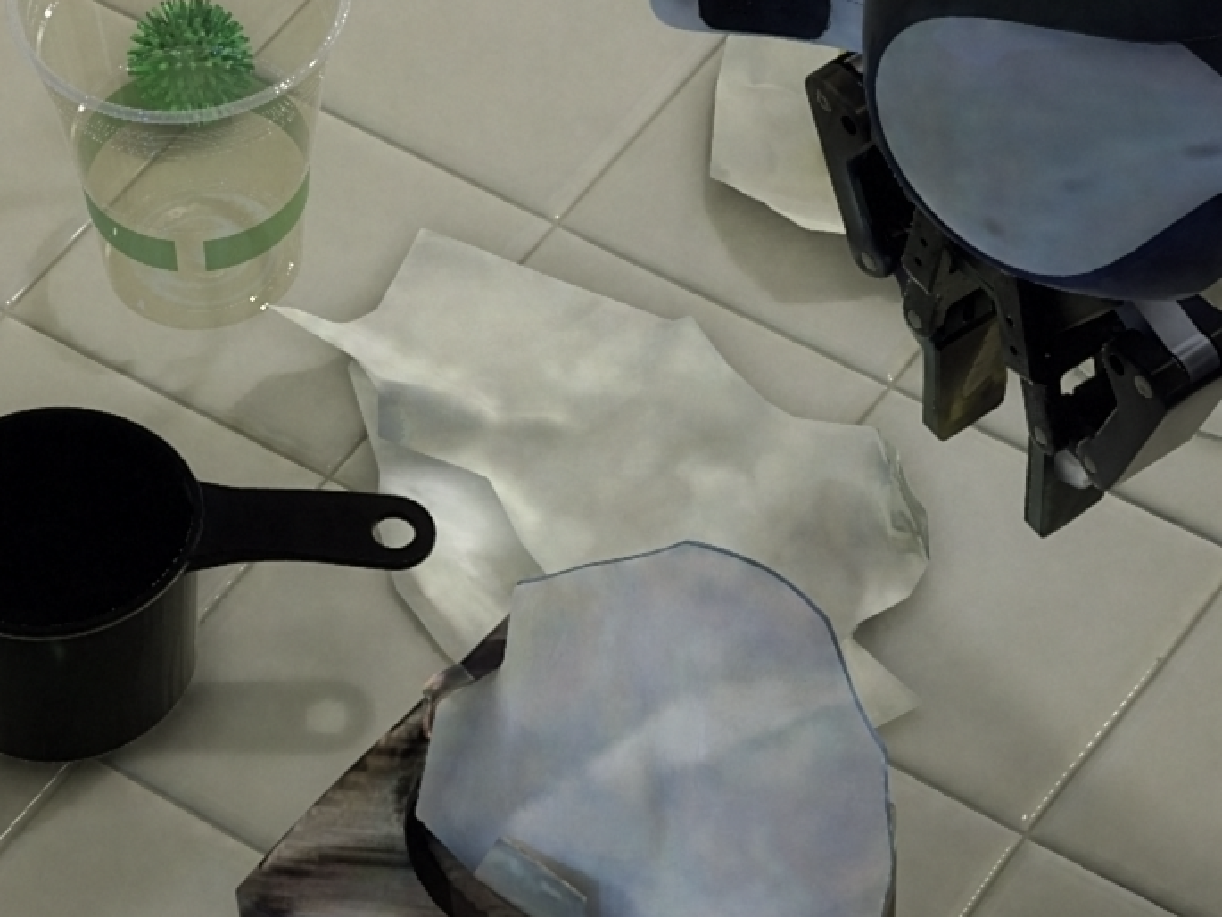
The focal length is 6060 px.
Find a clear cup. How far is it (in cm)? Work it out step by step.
Pixel: (193, 218)
Edge pixels: (66, 143), (340, 36)
Size in the image = sqrt((340 - 66)^2 + (143 - 36)^2) = 294 px
True size: about 8.4 cm
Distance from the camera = focal length * true size / size in the image = 6060 * 8.4 / 294 = 173.1 cm
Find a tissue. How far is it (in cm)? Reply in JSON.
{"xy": [632, 766], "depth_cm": 137.9}
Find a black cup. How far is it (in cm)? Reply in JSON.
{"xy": [81, 512], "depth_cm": 163.0}
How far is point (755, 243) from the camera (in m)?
1.71
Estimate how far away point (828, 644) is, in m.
1.34
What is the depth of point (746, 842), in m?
1.36
